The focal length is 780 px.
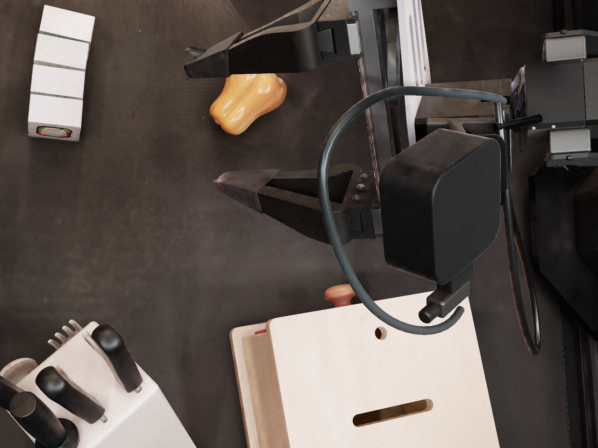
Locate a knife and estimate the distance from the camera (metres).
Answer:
(90,406), 0.427 metres

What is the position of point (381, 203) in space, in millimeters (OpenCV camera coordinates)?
(31, -8, 291)

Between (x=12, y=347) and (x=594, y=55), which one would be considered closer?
(x=12, y=347)

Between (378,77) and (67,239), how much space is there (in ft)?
1.05

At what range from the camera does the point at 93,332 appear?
0.41 m

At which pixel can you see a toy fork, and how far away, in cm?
[53, 342], 48.7 cm

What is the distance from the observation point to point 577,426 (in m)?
0.69

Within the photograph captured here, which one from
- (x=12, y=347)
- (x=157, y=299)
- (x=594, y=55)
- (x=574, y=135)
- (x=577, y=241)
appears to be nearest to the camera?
(x=574, y=135)

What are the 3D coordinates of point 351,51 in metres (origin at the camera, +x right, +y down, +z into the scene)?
(0.023, -0.077, 0.351)

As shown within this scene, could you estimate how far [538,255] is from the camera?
67.9cm

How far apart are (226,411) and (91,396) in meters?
0.18

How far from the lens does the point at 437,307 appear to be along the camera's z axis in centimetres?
30.5

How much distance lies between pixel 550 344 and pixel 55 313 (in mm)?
422

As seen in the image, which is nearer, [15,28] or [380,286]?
[15,28]

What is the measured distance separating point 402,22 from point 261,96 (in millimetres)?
285

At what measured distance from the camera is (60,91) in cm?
56.6

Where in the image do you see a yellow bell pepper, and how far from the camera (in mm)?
[236,111], 610 mm

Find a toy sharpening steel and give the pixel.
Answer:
(45, 425)

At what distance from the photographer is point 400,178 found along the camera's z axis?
11.09 inches

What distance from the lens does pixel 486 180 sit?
0.30m

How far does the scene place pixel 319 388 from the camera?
0.51 m
